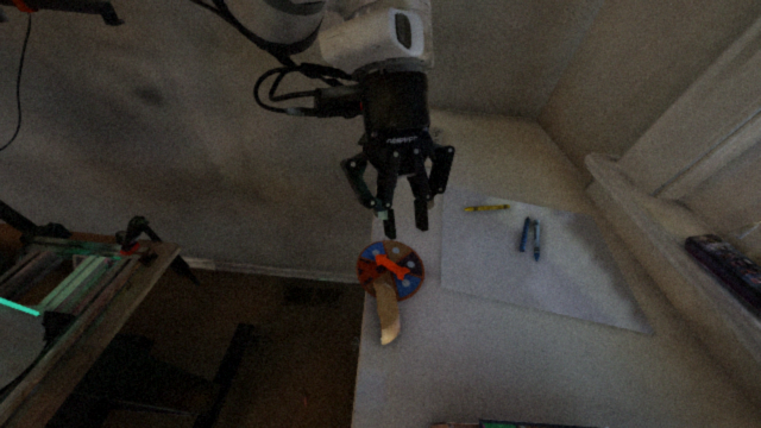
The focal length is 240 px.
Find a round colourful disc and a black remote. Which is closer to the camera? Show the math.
Round colourful disc: pixel (406, 270), depth ≈ 33.6 cm
Black remote: pixel (731, 258), depth ≈ 29.1 cm
Depths: 29.1 < 33.6
Answer: black remote
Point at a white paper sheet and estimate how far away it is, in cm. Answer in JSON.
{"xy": [576, 255], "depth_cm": 39.1}
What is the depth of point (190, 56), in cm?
66.9
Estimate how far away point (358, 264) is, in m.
0.342
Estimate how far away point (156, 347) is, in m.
1.170
